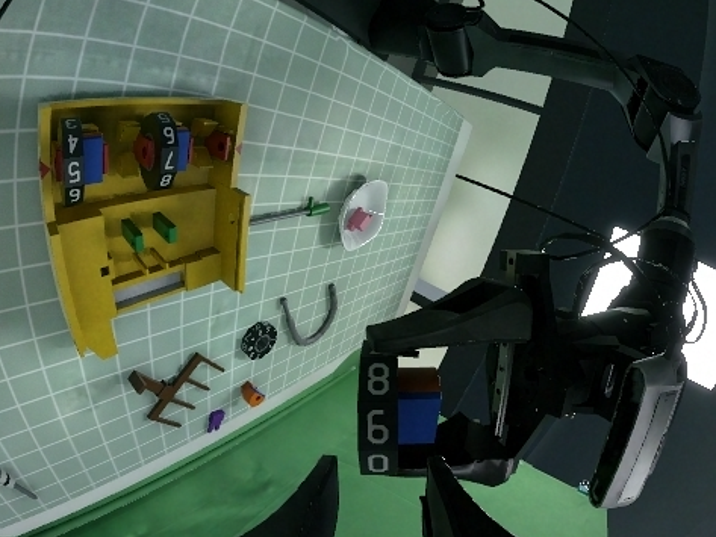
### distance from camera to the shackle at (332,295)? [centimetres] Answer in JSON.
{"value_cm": 68}

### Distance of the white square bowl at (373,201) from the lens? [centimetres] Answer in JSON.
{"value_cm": 64}

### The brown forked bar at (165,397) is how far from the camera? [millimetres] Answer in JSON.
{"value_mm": 411}

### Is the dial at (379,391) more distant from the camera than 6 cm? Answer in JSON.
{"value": true}

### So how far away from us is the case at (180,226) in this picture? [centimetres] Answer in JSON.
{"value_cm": 33}

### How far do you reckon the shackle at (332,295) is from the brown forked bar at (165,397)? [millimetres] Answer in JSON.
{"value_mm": 364}

